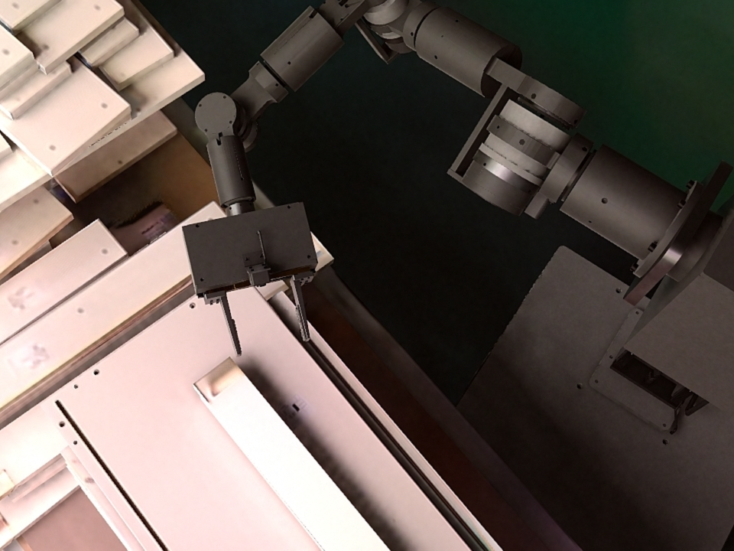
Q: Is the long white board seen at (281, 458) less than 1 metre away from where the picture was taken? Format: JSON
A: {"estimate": false}
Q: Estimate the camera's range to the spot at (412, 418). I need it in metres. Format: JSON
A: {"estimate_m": 1.63}
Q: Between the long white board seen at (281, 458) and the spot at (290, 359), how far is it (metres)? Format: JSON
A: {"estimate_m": 0.15}
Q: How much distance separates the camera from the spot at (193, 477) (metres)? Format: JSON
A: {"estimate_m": 1.32}
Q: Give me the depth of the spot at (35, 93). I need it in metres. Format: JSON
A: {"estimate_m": 1.39}
